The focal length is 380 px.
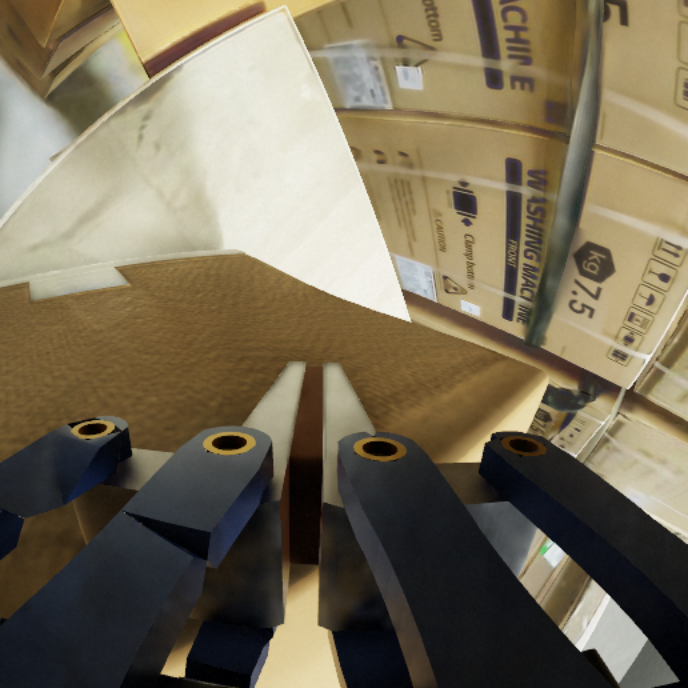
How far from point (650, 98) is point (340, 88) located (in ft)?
1.935

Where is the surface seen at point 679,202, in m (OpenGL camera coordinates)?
(0.518, 0.224, -0.394)

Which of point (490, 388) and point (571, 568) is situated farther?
point (571, 568)

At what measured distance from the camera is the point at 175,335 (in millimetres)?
141

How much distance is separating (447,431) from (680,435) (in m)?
1.150

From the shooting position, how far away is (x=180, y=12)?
0.673ft

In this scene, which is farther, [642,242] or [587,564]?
[642,242]

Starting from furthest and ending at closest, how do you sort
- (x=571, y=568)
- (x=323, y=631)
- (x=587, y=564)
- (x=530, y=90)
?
(x=571, y=568) > (x=530, y=90) > (x=323, y=631) > (x=587, y=564)

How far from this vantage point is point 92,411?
8.5 centimetres

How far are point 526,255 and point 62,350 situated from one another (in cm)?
81.5

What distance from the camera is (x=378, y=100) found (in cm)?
65.7

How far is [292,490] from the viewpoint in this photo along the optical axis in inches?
1.95

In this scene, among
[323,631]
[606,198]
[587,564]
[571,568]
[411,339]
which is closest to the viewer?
[587,564]

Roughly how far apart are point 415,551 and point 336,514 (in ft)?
0.048

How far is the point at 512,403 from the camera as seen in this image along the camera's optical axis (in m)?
0.120

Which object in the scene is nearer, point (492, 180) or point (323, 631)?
point (323, 631)

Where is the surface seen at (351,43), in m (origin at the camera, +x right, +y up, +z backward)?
(0.022, 0.571, -0.562)

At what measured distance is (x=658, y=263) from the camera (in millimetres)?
498

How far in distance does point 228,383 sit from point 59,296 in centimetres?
13.1

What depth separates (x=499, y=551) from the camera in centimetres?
3.9

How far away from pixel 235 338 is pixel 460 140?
653 mm

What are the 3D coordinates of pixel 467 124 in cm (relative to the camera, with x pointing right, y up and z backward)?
(22.4, 39.4, -57.9)

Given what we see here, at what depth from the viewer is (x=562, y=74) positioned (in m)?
0.391
